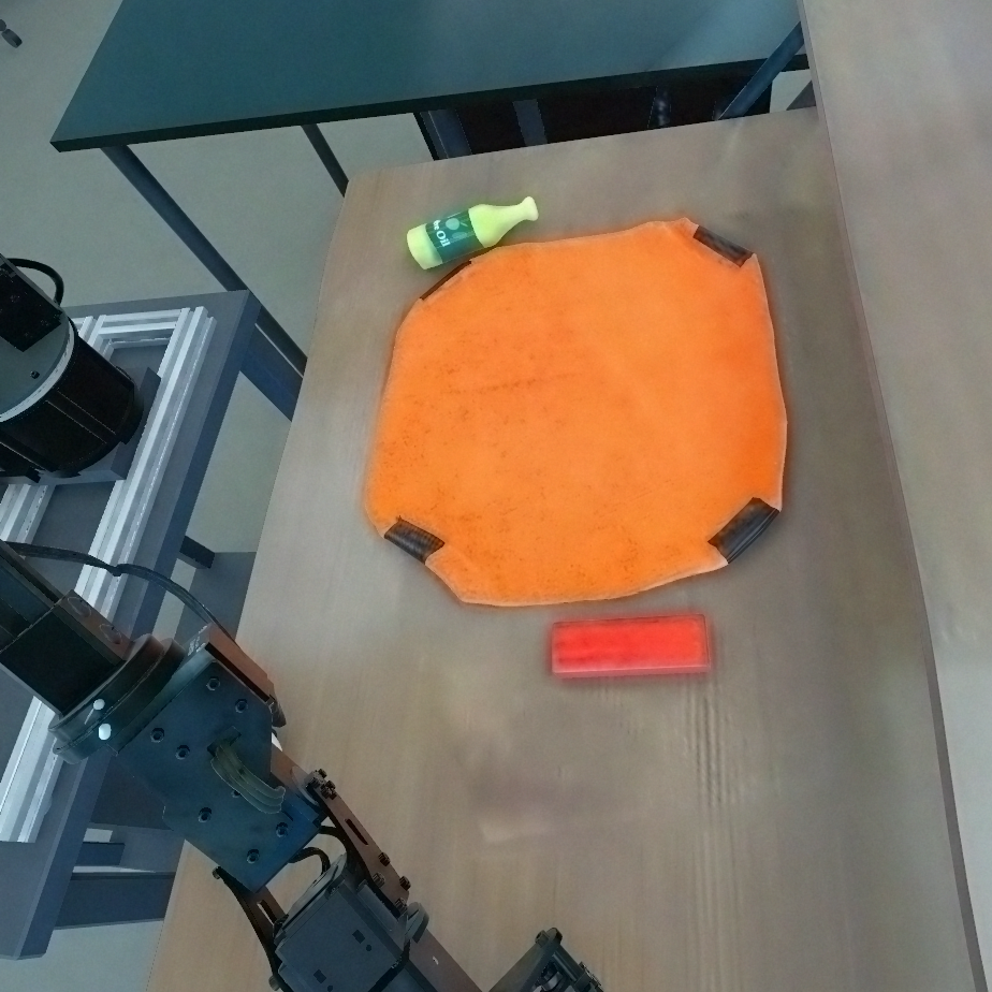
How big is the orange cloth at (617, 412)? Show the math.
Actual span ≈ 28.1 cm
Opposite edges: (373, 452), (780, 386)
Span in pixels = √((780 − 373)² + (452 − 386)²) = 412 px
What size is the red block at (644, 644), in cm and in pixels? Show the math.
Actual span ≈ 8.7 cm
Opposite edges: (551, 649), (708, 642)
Span in pixels = √((708 − 551)² + (649 − 642)²) = 157 px
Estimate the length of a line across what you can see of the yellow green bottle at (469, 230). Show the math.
Actual span ≈ 10.4 cm
Opposite edges: (411, 251), (536, 207)
Span in pixels = √((536 − 411)² + (251 − 207)²) = 133 px
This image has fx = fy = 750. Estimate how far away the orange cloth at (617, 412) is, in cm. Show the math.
Depth = focal length × actual span ÷ span in pixels = 750 × 28.1 ÷ 412 = 51.2 cm
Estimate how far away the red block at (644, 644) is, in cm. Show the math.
Depth = focal length × actual span ÷ span in pixels = 750 × 8.7 ÷ 157 = 41.6 cm
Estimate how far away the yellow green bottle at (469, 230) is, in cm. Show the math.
Depth = focal length × actual span ÷ span in pixels = 750 × 10.4 ÷ 133 = 58.6 cm
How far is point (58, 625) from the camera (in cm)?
24.6
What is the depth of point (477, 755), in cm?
42.0
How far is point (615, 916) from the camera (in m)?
0.369
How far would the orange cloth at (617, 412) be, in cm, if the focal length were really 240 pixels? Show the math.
Depth = focal length × actual span ÷ span in pixels = 240 × 28.1 ÷ 412 = 16.4 cm
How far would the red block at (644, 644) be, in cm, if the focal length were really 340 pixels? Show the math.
Depth = focal length × actual span ÷ span in pixels = 340 × 8.7 ÷ 157 = 18.8 cm
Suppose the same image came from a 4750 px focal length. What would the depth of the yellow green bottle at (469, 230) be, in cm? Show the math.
Depth = focal length × actual span ÷ span in pixels = 4750 × 10.4 ÷ 133 = 371.4 cm
